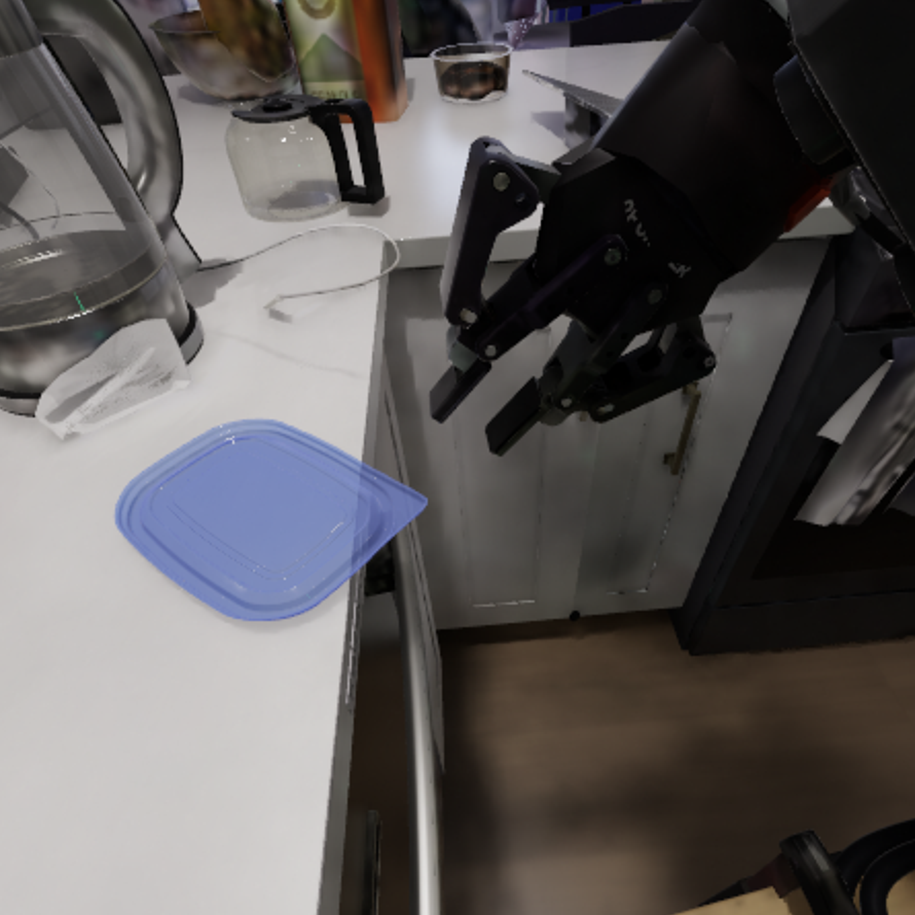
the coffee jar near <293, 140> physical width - 6 inches
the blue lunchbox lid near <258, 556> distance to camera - 12 inches
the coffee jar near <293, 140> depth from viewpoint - 22 inches
